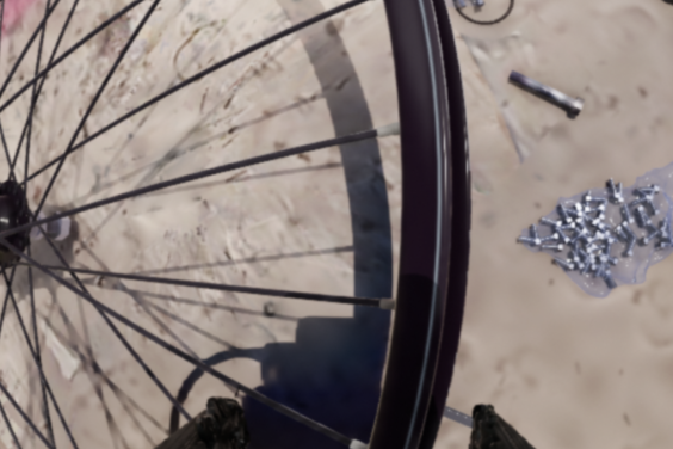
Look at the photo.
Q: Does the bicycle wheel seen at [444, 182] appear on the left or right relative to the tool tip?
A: right
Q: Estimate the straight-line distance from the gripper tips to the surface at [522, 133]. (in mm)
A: 243 mm
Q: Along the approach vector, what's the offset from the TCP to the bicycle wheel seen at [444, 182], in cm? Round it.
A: 5 cm
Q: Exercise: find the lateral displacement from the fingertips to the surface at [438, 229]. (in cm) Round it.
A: right by 2 cm
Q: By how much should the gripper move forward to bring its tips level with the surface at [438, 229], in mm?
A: 45 mm
